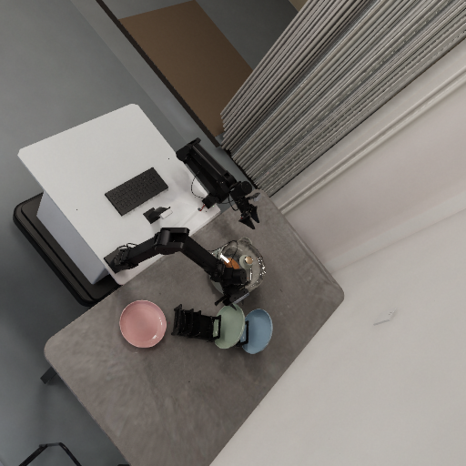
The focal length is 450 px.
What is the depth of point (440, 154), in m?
2.328
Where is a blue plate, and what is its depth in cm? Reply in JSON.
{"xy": [259, 319], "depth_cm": 202.3}
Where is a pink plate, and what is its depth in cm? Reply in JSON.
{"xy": [143, 322], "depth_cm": 186.4}
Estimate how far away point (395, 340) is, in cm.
160.1
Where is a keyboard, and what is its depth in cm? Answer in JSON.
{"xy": [150, 183], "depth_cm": 212.8}
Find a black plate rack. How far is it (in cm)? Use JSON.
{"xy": [196, 322], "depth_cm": 197.4}
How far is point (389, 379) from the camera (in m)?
1.397
